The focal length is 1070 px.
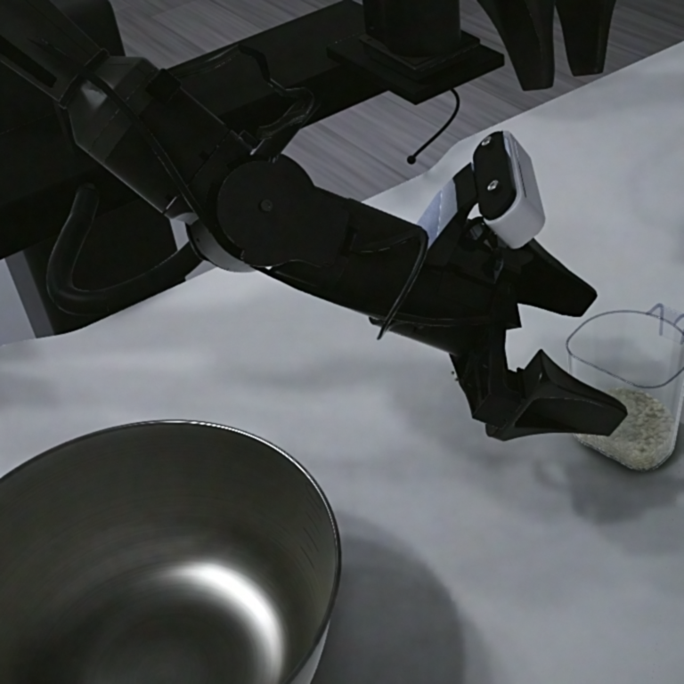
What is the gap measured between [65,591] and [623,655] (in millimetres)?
315

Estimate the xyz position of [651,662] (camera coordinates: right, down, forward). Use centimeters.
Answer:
(16.3, 16.9, 56.3)

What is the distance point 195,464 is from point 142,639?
0.102m

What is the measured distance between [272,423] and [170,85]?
0.914 feet

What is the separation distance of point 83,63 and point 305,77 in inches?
22.25

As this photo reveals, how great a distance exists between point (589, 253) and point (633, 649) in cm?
36.0

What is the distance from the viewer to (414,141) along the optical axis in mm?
2476

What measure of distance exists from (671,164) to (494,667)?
52.3 centimetres

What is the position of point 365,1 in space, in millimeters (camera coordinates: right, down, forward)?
(23, -326, 1023)

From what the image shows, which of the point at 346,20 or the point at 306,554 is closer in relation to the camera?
the point at 306,554

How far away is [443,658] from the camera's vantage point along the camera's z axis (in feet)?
1.902

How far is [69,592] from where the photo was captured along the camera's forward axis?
619 millimetres

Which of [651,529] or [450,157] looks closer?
[651,529]

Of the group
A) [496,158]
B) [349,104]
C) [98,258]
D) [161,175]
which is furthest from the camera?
[98,258]

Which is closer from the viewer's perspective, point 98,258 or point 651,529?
point 651,529

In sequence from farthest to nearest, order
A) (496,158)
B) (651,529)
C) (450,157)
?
1. (450,157)
2. (651,529)
3. (496,158)

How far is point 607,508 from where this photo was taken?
645 mm

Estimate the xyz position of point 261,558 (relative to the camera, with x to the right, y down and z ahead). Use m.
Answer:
(-0.047, 0.125, 0.616)

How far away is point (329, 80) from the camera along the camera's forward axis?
3.553ft

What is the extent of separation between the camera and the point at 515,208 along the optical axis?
536 millimetres

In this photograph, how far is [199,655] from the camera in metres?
0.591

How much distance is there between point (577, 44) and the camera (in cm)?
71.1

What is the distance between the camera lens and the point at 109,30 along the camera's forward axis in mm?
1074
